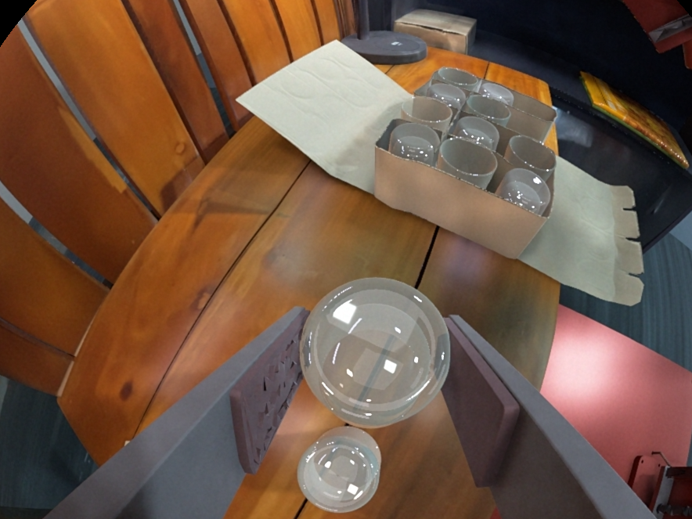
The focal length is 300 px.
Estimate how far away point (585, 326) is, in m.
0.384
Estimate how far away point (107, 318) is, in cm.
23.8
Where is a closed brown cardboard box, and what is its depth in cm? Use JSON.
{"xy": [461, 35], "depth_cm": 42.2}
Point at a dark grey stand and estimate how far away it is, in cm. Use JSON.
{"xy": [391, 41], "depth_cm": 42.6}
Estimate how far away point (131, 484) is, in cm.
2.0
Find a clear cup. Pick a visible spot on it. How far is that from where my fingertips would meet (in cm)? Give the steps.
Where the fingertips would meet: at (375, 342), depth ≈ 9.6 cm
Clear cup: at (356, 329), depth ≈ 8.0 cm
Ahead = object depth − fingertip depth = 8.0 − 9.6 = -1.6 cm
Right of the fingertips ≈ -0.6 cm
Down from the fingertips ≈ -0.6 cm
Distance = √(ahead² + right² + down²) = √((-1.6)² + (-0.6)² + (-0.6)²) = 1.8 cm
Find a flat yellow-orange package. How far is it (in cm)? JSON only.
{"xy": [609, 102], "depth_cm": 40.3}
